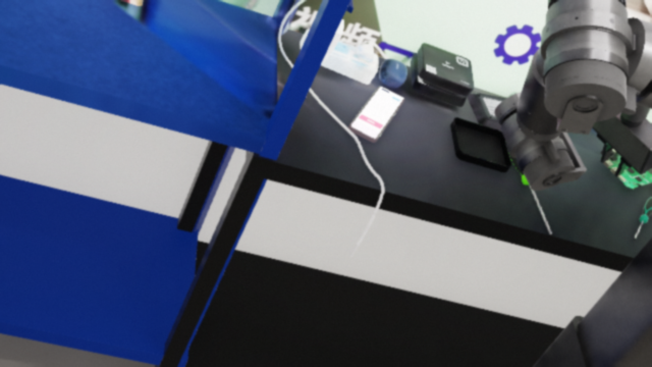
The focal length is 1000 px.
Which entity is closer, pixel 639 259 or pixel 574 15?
pixel 574 15

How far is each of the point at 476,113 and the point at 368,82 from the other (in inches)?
9.35

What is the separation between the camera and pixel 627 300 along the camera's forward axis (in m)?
1.546

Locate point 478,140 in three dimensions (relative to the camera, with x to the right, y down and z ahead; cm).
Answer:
(29.4, -8.4, 193.3)

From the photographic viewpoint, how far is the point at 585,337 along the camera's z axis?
1.629 meters

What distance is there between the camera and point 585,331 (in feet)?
5.359

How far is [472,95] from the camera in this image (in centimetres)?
203.4

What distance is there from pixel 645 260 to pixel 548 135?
251 mm

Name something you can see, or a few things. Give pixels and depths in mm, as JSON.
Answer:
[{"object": "black box", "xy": [456, 76], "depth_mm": 1935}, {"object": "smartphone", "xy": [379, 120], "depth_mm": 1842}, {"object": "blue computer mouse", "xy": [393, 77], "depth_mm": 1937}]

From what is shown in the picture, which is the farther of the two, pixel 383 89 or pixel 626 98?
pixel 383 89

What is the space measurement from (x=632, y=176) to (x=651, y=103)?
841mm

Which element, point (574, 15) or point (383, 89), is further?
point (383, 89)

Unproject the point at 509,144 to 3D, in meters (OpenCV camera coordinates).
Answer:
(0.286, -0.061, 1.556)

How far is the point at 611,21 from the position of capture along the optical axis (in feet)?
3.808

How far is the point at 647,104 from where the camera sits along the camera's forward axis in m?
1.224

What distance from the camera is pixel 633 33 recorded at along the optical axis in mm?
1208

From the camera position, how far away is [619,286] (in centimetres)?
157.3

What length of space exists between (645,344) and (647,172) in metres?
0.652
